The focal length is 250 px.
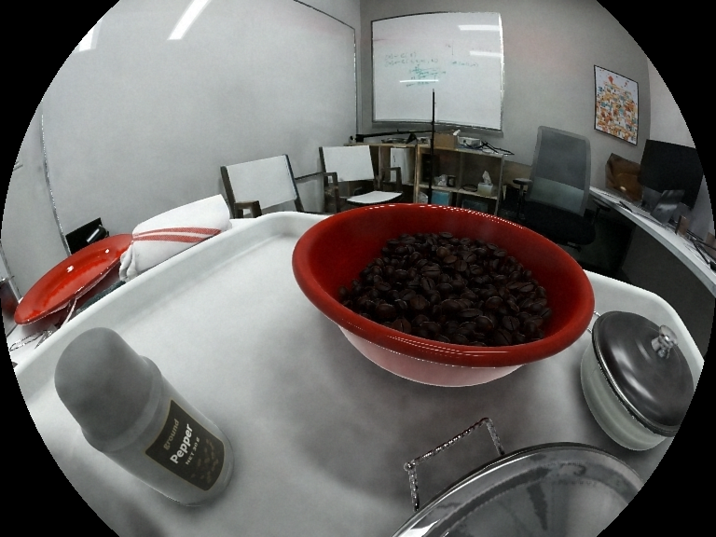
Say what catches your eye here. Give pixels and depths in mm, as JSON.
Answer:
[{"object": "armchair", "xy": [375, 198], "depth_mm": 1753}, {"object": "round lidded container", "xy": [622, 345], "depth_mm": 69}, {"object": "red plate", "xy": [77, 270], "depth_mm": 226}, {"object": "red bowl", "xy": [330, 247], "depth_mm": 153}, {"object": "grey cylindrical shaker", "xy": [109, 370], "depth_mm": 35}, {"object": "office chair", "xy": [542, 209], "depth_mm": 1208}]

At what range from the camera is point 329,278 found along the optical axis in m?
0.14

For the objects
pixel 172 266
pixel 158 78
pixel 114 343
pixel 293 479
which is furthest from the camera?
pixel 158 78

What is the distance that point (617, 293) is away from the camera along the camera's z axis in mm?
123

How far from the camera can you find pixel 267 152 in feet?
4.69

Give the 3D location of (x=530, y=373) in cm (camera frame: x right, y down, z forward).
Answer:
(9.6, 5.9, 10.6)

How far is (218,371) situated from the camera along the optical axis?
115 mm

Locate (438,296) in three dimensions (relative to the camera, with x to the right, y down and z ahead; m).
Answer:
(0.045, 0.015, 0.133)

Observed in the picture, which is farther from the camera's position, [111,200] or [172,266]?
[111,200]

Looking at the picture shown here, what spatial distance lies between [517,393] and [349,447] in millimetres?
87

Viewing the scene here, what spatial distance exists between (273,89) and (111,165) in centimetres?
111.0

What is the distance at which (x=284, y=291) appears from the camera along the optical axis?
184mm

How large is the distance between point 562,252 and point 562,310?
4.5 cm

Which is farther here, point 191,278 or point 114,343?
point 191,278

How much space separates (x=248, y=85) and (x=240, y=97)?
0.348ft

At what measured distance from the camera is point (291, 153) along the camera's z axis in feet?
5.29

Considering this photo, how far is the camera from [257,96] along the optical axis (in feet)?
3.95

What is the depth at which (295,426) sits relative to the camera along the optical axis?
9.2 cm
